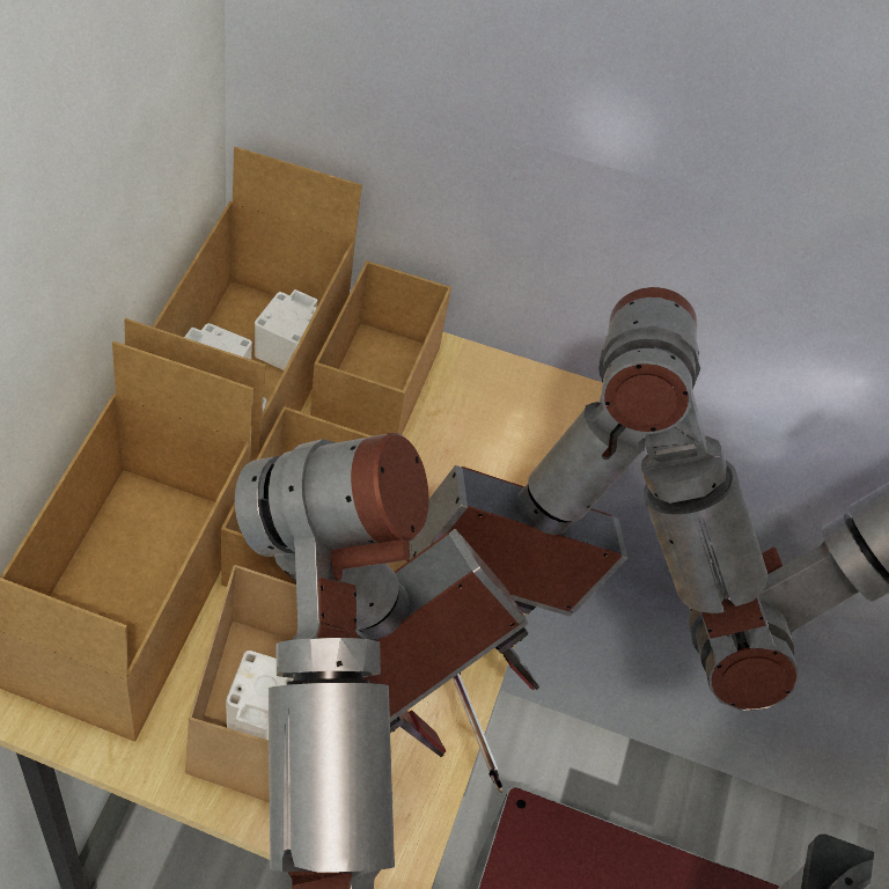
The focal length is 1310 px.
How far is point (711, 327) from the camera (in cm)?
136.5
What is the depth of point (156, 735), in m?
1.211
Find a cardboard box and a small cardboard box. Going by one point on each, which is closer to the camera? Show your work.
Cardboard box: pixel (138, 531), depth: about 133.5 cm
Small cardboard box: pixel (362, 361), depth: about 148.0 cm
Comparison: 133.5 < 148.0
Closer to the camera: cardboard box
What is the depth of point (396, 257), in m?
1.459
